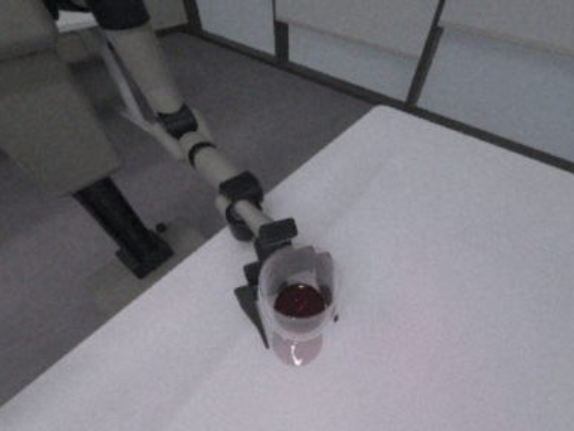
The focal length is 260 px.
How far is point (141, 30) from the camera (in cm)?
47.0
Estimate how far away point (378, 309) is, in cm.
41.4
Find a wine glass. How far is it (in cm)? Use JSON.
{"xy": [293, 289], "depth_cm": 30.6}
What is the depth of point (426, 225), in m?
0.53
